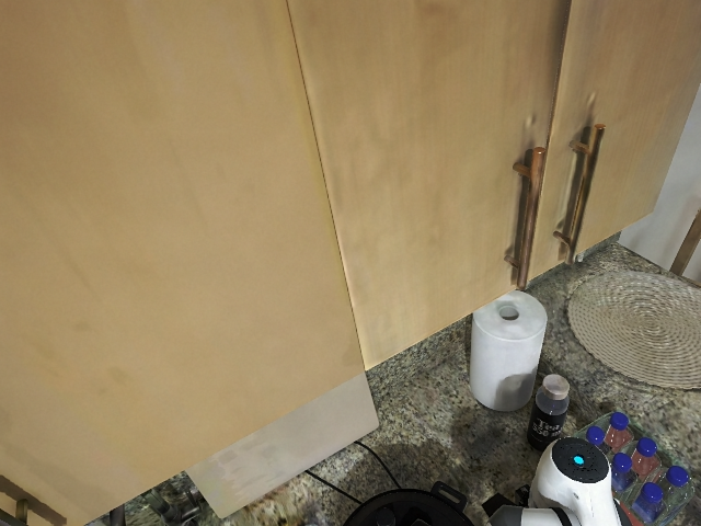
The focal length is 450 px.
Looking through the camera, the cabinet door located at (411,81) is about 384 mm away.
Comparing the surface at (349,302) and the paper towel roll located at (513,323), the smaller distance from the camera belongs to the surface at (349,302).
Of the dark bottle located at (548,400) and the round woven placemat located at (641,342), the more distant from the viewpoint is the round woven placemat.
